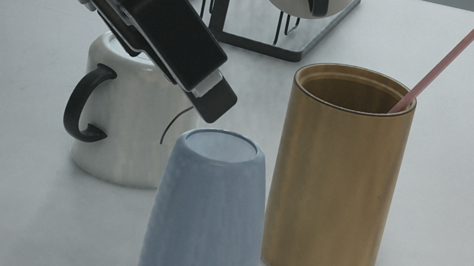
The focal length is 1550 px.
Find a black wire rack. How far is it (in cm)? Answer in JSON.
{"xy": [286, 54], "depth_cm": 140.2}
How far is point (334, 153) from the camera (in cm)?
99.4
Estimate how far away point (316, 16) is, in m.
1.358
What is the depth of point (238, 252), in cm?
94.3
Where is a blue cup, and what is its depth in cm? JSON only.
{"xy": [217, 176], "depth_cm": 92.1}
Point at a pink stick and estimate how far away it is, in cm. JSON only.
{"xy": [462, 46], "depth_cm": 98.5}
